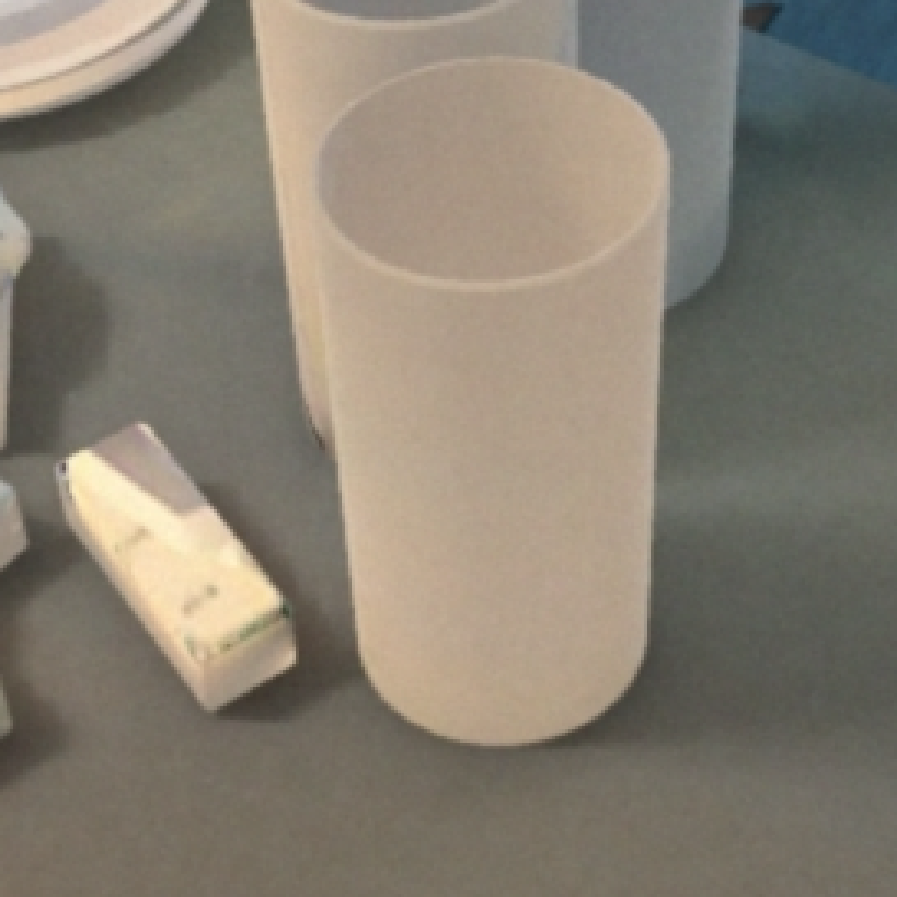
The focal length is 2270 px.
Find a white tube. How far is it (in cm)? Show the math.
Position in the image: (501, 169)
Endpoints: (489, 55), (489, 745)
Apparent span = 745 - 55 = 690 px
Physical span ~ 18.2 cm
Distance = focal length * physical span / apparent span = 2270 * 18.2 / 690 = 59.9 cm
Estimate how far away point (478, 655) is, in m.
0.58
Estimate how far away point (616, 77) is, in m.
0.65
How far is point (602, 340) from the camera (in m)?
0.51
